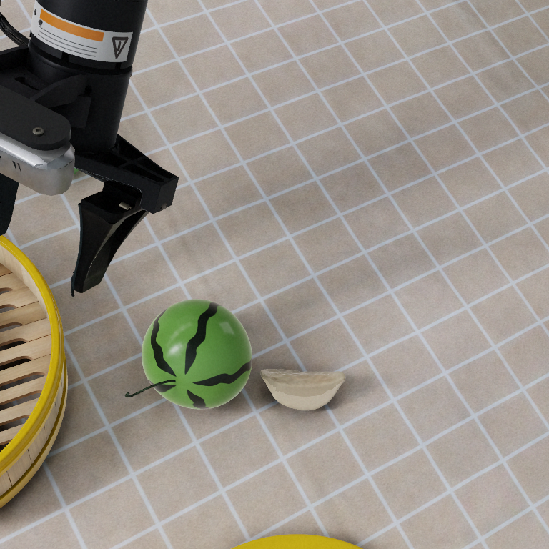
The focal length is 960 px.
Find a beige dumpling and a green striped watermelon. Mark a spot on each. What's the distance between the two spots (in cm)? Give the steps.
Beige dumpling: at (312, 395), depth ≈ 68.3 cm
Green striped watermelon: at (210, 374), depth ≈ 63.0 cm
Offset in the image plane ≈ 6.7 cm
Depth offset = 68.3 - 63.0 = 5.3 cm
Distance = √(offset in the image plane² + depth offset²) = √(6.7² + 5.3²) = 8.5 cm
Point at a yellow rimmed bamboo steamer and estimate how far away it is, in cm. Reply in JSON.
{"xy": [41, 315], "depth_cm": 66.7}
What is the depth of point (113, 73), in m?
0.531
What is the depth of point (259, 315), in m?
0.727
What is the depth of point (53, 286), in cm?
70.8
